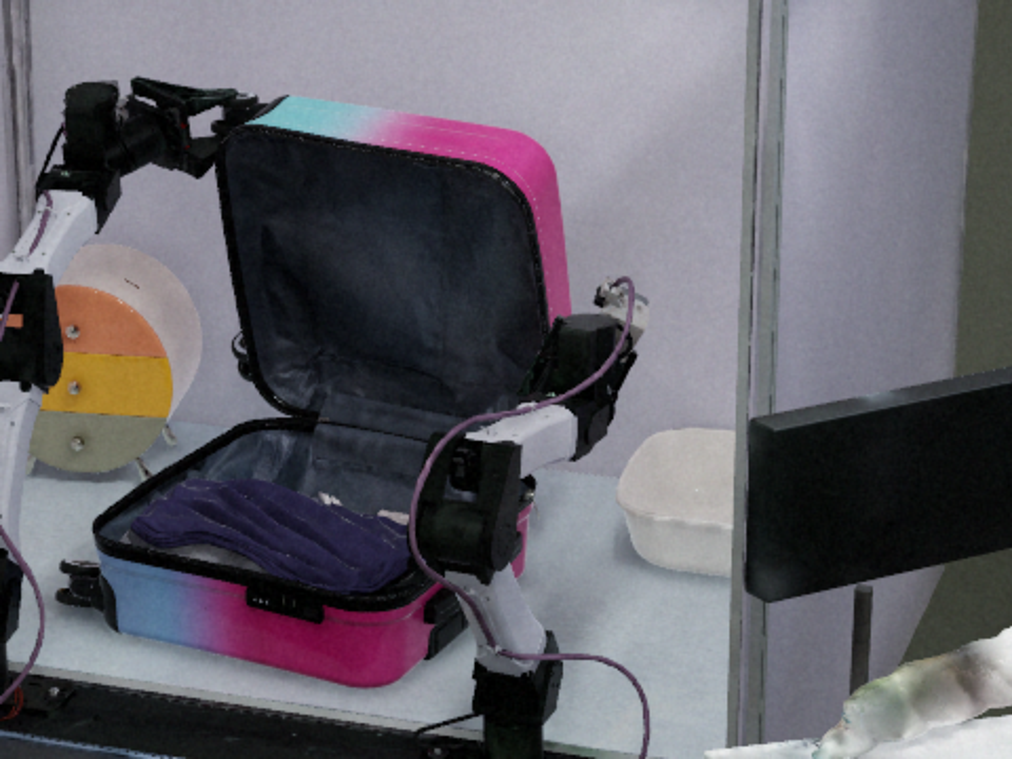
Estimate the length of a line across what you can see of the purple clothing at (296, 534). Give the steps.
Real span ≈ 30.6 cm
Endpoints: (154, 499), (406, 562)
Span in the image = √((406 - 154)² + (562 - 499)²) = 260 px
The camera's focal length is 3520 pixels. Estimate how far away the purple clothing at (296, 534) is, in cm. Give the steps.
Depth = focal length · real span / span in the image = 3520 · 30.6 / 260 = 414.3 cm
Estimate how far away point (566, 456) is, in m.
3.628
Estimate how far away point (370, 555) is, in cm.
397.2
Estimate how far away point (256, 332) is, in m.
4.263
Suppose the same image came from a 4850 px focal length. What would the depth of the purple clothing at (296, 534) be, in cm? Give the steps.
Depth = focal length · real span / span in the image = 4850 · 30.6 / 260 = 570.8 cm
